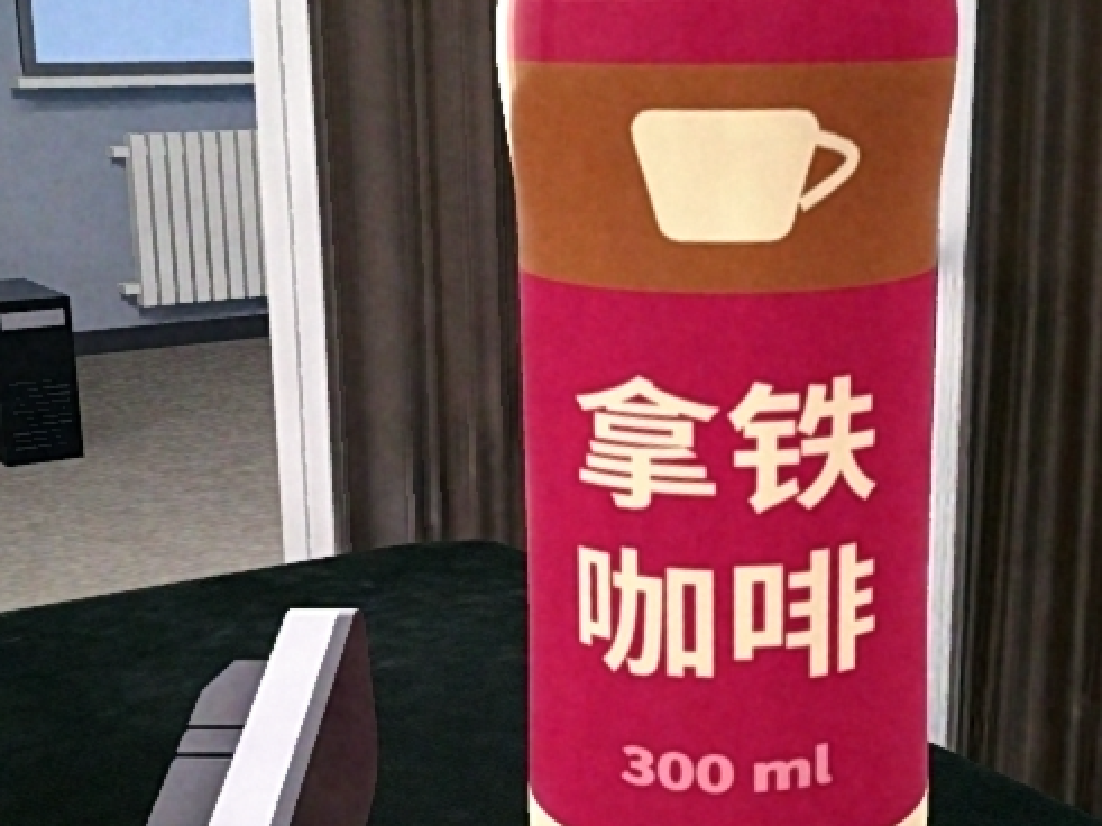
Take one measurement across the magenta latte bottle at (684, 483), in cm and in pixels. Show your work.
Physical size ≈ 5.2 cm
Edges: (525, 483), (929, 483)
Size in pixels = 929 - 525 = 404 px
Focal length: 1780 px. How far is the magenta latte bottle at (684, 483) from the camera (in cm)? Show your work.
Depth = focal length · physical size / size in pixels = 1780 · 5.2 / 404 = 22.9 cm
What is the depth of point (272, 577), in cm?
101.8
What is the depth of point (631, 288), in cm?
21.2
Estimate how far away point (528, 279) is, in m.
0.226
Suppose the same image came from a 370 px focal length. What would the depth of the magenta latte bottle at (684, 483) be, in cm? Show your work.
Depth = focal length · physical size / size in pixels = 370 · 5.2 / 404 = 4.8 cm
